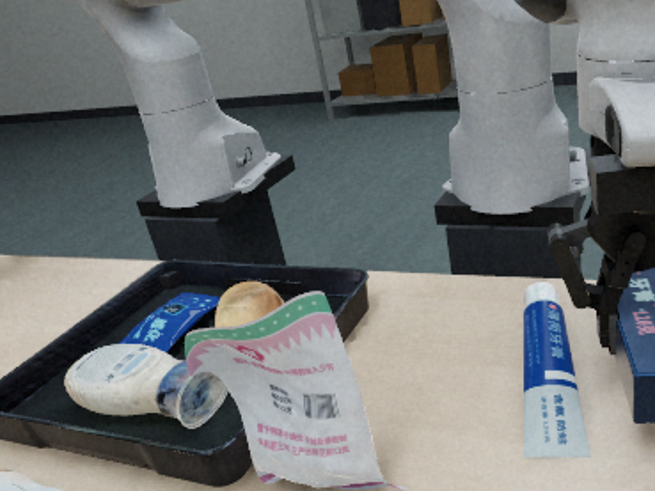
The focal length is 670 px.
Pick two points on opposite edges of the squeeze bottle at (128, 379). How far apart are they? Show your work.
Real span ≈ 14.4 cm
Opposite edges: (69, 370), (225, 396)
Span in pixels = sqrt((225 - 69)^2 + (396 - 370)^2) = 158 px
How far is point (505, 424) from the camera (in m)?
0.505
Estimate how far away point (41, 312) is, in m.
0.807
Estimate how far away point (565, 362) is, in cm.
52.7
